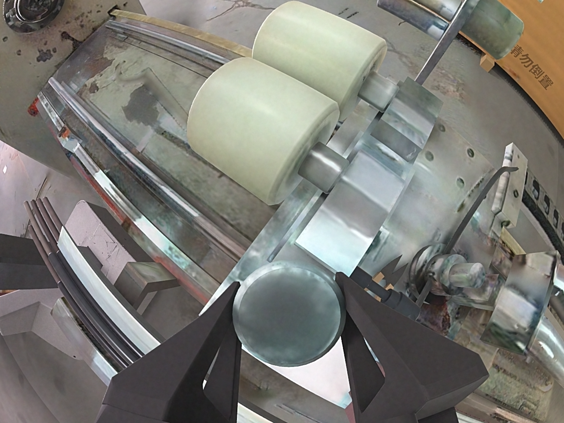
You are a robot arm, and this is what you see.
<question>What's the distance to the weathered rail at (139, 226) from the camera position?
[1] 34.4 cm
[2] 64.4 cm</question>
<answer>1</answer>
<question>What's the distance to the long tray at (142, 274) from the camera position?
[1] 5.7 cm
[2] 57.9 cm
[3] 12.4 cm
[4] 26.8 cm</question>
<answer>4</answer>
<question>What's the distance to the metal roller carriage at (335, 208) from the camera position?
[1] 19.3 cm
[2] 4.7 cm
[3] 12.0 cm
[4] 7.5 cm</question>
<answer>3</answer>
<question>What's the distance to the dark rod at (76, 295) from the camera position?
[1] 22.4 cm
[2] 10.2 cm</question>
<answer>1</answer>
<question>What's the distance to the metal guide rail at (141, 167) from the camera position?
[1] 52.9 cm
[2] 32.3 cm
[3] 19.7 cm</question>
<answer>2</answer>
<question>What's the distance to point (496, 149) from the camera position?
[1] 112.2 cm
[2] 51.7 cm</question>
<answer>1</answer>
